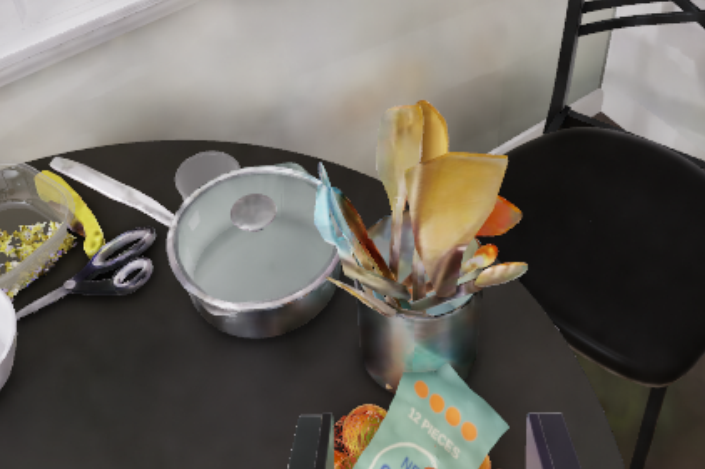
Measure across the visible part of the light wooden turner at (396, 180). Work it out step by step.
Real size ~ 17.1 cm
Opposite edges: (390, 268), (402, 105)
Size in the image = sqrt((402 - 390)**2 + (268 - 105)**2) = 163 px
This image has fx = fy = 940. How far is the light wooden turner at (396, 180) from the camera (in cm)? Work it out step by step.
Distance from the camera = focal length * real size / size in the image = 940 * 17.1 / 163 = 98.6 cm
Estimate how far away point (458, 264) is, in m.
0.869
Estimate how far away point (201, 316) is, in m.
1.082
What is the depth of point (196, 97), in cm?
148.8
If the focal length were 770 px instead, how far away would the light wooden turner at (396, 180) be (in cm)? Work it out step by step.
Distance from the camera = focal length * real size / size in the image = 770 * 17.1 / 163 = 80.8 cm
